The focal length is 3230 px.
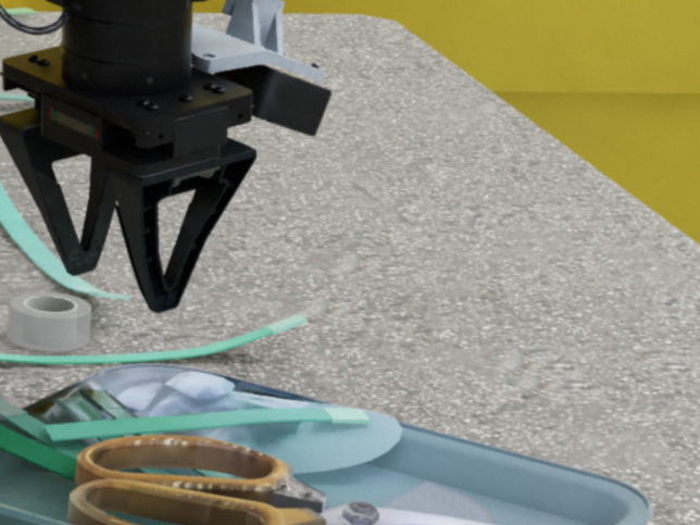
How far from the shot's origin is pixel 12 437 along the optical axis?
1.43m

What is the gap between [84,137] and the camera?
1.40m

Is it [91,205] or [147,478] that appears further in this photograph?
[91,205]

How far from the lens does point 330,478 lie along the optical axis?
1.47 meters

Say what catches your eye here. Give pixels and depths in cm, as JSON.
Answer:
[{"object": "light green strip", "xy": [40, 251], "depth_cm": 176.2}, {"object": "tape roll", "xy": [39, 329], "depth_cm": 160.3}]

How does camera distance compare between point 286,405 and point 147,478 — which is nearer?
point 147,478

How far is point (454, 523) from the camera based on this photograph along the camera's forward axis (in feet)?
4.57

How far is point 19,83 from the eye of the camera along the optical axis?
143.4 cm

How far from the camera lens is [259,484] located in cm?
139.4

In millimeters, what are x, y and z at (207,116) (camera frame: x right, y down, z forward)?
(-62, -63, 1398)

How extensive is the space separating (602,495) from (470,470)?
0.214 feet

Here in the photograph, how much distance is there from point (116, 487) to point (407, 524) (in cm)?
12.5

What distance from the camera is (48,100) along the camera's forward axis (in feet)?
4.65

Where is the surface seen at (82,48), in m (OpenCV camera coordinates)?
(-0.116, -0.093, 1.401)

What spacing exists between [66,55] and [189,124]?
0.07 m

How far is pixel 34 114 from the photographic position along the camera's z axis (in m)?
1.46

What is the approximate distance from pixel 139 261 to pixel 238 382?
0.13 m
